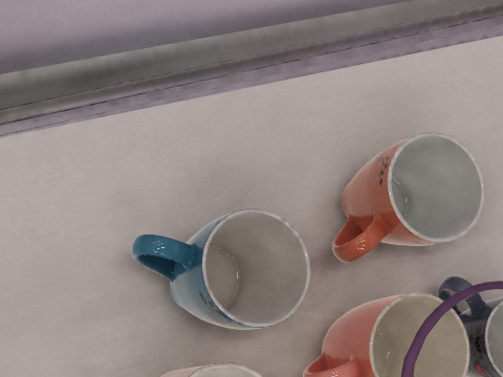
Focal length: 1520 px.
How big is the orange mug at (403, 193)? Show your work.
True size ≈ 11.5 cm
Edges: (341, 206), (482, 177)
Size in the image = √((482 - 341)² + (206 - 177)²) = 144 px
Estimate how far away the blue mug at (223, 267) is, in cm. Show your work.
True size ≈ 7.8 cm
Edges: (211, 220), (239, 329)
Size in the image = √((239 - 211)² + (329 - 220)²) = 113 px
Depth = focal length · true size / size in the image = 1520 · 7.8 / 113 = 104.9 cm
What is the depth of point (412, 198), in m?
1.207
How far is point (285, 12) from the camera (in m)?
1.216
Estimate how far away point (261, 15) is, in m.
1.202
